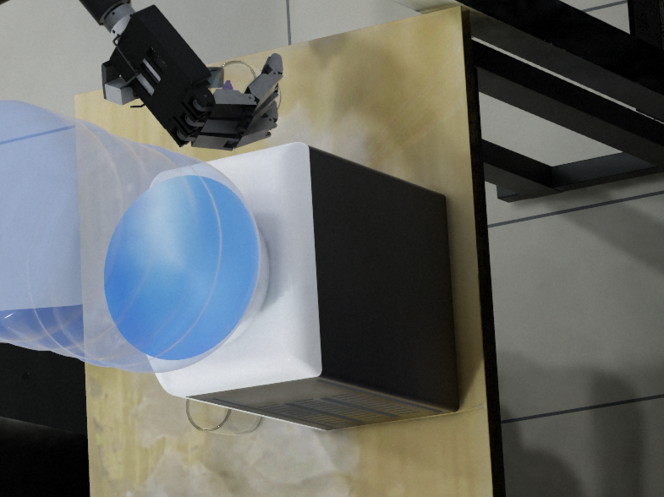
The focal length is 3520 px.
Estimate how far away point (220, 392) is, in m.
4.219
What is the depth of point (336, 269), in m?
4.209
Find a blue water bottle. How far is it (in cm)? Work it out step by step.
Location: (21, 214)
Opposite edges: (55, 352), (107, 130)
Size in the image = √((107 − 55)² + (352 − 130)²) = 228 px
Real size ≈ 25.2 cm
Distance = focal length × real size ÷ size in the image = 3520 × 25.2 ÷ 228 = 389.1 cm
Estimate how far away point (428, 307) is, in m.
4.388
